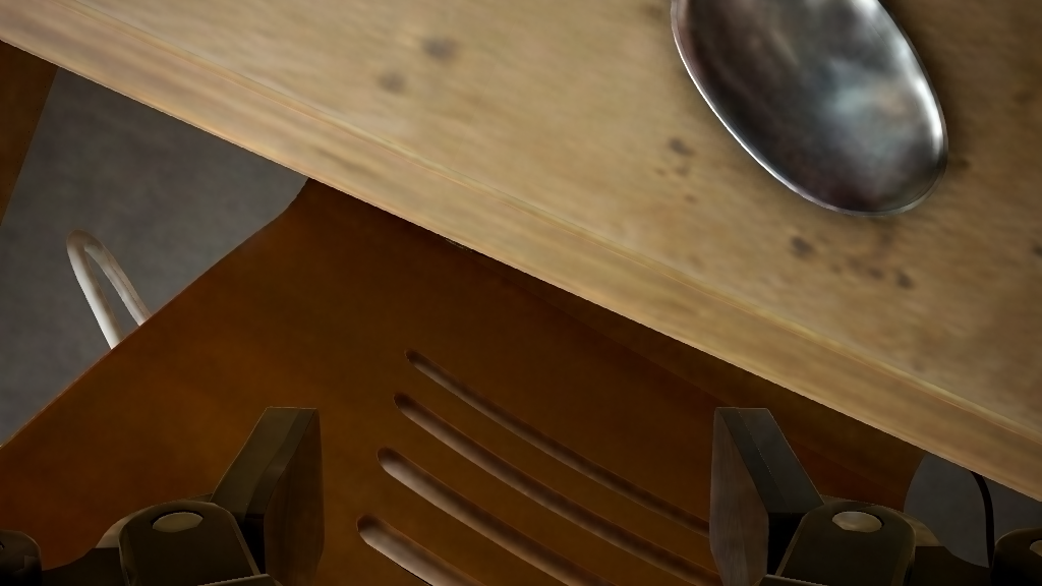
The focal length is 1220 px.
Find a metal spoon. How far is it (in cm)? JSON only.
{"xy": [888, 147], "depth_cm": 24.5}
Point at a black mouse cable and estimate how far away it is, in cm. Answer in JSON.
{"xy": [990, 552], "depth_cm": 47.9}
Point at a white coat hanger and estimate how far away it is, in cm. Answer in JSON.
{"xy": [79, 262], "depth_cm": 40.1}
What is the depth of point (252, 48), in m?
0.249
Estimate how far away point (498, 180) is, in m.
0.255
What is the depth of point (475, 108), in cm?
25.2
